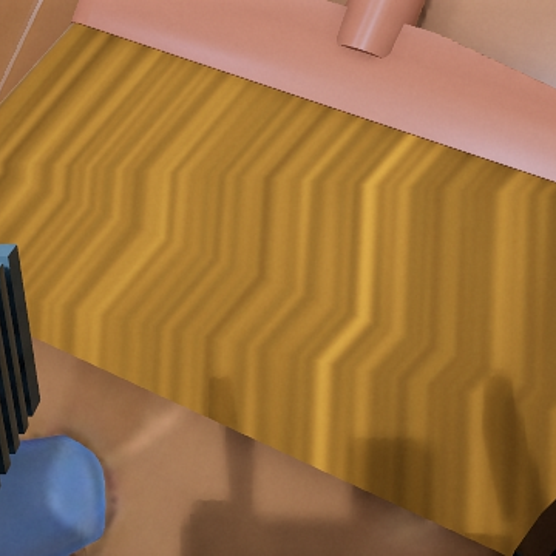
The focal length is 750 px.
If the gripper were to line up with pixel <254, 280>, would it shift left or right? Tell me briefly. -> Left, as far as I can tell.
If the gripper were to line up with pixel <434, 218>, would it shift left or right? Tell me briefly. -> Right, as far as I can tell.
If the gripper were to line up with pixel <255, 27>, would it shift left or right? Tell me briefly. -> Left, as far as I can tell.
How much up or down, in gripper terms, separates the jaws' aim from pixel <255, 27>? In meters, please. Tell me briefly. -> Roughly 0.014 meters up.
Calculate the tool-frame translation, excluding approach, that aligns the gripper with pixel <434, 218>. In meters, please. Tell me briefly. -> Shift 0.050 meters right and 0.044 meters down.
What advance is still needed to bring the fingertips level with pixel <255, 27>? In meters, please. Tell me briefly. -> Approximately 0.207 meters.
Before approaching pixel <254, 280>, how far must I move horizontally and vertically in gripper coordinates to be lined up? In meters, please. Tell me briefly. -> Go 0.013 meters left and 0.068 meters down.
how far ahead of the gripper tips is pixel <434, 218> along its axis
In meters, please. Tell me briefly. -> 0.157 meters or so.
